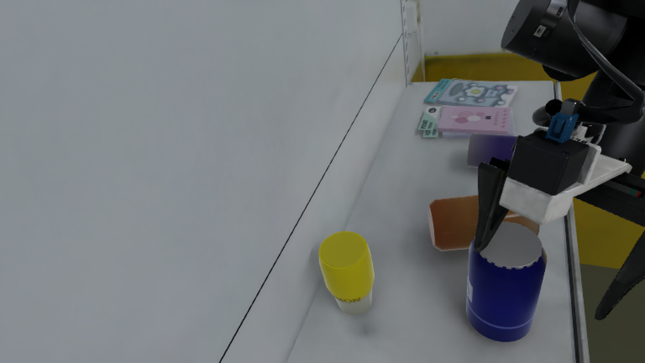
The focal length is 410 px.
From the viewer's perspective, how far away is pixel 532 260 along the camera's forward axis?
0.342 m

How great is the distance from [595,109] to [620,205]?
0.263 feet

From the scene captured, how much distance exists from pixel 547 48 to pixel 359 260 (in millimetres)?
247

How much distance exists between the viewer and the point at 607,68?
0.693ft

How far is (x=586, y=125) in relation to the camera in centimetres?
25.1

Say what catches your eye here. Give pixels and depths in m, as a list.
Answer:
- yellow white container (355, 291): 0.429 m
- grey blue pocket notebook (492, 94): 0.755 m

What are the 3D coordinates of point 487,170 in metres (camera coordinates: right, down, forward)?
(0.134, -0.009, 0.328)

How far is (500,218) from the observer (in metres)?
0.357

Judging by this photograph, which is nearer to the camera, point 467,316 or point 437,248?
point 467,316

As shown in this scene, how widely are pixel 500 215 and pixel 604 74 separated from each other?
13.4cm

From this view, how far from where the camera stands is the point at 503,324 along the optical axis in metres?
0.386

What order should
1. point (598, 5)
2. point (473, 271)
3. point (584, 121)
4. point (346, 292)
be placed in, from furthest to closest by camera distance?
point (346, 292), point (473, 271), point (598, 5), point (584, 121)

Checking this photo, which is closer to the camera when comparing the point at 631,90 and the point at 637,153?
the point at 631,90

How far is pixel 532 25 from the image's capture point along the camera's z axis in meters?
0.272

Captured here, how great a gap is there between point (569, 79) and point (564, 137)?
0.355 feet

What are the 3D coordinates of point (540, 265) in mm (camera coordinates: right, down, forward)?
(186, 72, 346)

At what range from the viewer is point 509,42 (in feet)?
0.949

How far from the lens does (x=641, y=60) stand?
0.268 meters
